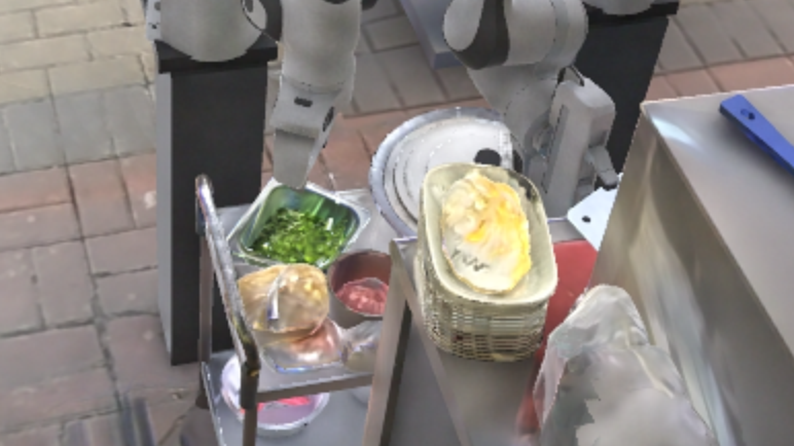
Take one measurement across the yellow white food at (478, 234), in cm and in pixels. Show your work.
Actual size ≈ 8.9 cm
Opposite edges: (442, 236), (528, 232)
Size in pixels = √((528 − 442)² + (236 − 232)²) = 86 px
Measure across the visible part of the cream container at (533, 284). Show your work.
Actual size ≈ 13.1 cm
Opposite edges: (428, 239), (549, 228)
Size in pixels = √((549 − 428)² + (239 − 228)²) = 121 px
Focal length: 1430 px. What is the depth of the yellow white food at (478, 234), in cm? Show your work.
Distance = focal length × actual size / size in pixels = 1430 × 8.9 / 86 = 148.0 cm
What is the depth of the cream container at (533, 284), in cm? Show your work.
Distance = focal length × actual size / size in pixels = 1430 × 13.1 / 121 = 154.8 cm
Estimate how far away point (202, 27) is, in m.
1.966
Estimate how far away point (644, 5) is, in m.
2.121
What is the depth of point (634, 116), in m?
2.282
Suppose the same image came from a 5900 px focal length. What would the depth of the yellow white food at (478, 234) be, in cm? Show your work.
Distance = focal length × actual size / size in pixels = 5900 × 8.9 / 86 = 610.6 cm
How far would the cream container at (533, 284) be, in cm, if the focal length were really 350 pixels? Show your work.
Distance = focal length × actual size / size in pixels = 350 × 13.1 / 121 = 37.9 cm
